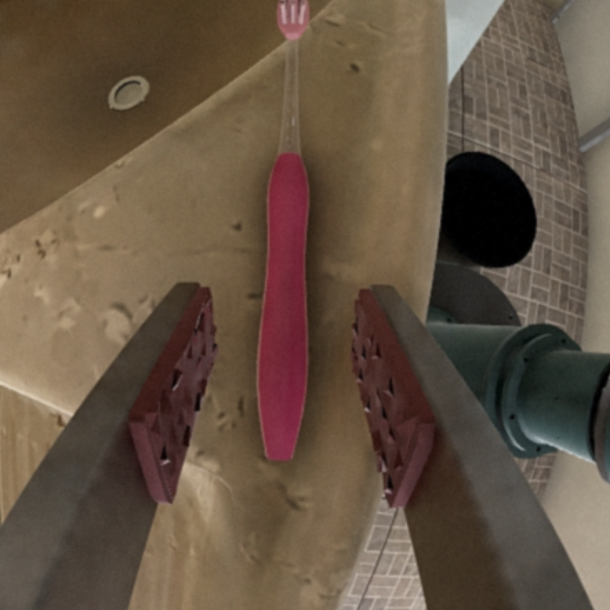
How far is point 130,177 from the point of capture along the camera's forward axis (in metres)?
0.115

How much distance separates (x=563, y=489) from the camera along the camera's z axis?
0.937 metres

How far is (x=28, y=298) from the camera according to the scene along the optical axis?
111 mm

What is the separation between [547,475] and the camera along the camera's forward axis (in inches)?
40.71

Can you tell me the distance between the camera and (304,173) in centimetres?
10.9

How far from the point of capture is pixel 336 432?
10.6cm

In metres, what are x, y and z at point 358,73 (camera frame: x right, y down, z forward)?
(0.022, -0.089, 0.120)

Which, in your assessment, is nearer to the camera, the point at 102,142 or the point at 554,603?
the point at 554,603

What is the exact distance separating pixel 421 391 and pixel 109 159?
375 mm

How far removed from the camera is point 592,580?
0.626 metres

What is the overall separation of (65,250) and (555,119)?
1714 millimetres

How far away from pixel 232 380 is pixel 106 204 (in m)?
0.077

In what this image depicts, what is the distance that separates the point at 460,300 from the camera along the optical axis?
0.777m

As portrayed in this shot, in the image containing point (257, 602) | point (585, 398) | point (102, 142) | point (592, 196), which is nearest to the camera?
point (257, 602)

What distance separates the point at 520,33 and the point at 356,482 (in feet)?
6.539

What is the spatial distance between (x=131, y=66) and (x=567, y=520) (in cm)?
157.1

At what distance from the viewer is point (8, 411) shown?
17.4cm

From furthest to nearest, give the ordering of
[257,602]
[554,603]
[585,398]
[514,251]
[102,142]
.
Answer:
[514,251]
[102,142]
[585,398]
[257,602]
[554,603]

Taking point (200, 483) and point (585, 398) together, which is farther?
point (585, 398)

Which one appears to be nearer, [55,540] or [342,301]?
[55,540]

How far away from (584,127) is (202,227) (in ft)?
5.677

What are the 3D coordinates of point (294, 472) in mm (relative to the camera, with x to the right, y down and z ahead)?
(-3, 54, 109)

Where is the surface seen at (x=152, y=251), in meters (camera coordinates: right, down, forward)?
(-0.050, -0.018, 0.113)
